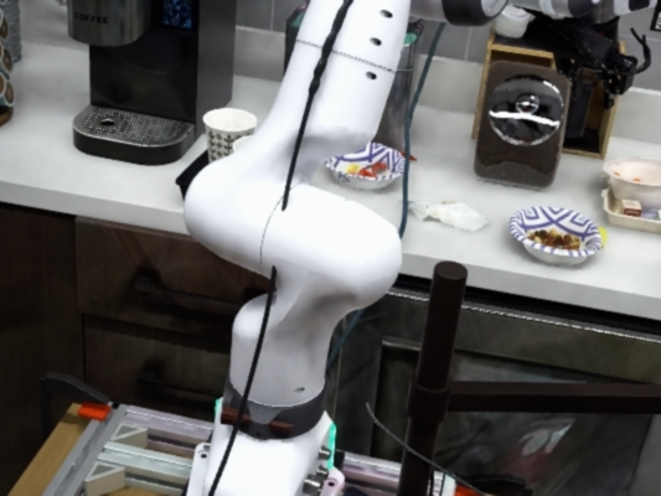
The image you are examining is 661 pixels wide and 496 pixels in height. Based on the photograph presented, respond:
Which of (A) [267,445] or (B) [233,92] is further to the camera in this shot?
(B) [233,92]

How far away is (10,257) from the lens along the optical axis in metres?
1.855

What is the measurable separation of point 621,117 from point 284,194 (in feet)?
4.021

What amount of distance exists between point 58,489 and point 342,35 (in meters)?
0.643

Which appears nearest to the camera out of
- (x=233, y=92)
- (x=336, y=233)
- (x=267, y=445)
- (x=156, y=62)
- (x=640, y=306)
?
(x=336, y=233)

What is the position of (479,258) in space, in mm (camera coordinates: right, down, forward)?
(235, 17, 1692)

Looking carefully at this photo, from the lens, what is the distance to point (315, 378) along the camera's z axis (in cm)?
120.9

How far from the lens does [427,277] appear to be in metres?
1.702

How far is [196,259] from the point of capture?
5.759 ft

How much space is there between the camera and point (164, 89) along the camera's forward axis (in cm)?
191.4

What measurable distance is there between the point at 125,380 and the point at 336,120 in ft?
3.297

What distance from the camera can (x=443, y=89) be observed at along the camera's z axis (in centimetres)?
217.8

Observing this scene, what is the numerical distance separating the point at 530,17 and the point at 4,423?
127.9 cm

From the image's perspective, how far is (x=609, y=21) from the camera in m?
1.582

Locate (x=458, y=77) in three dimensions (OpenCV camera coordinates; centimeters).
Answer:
(25.7, -34.3, 215.9)

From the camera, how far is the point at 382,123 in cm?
196.0

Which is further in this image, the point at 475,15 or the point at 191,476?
the point at 191,476
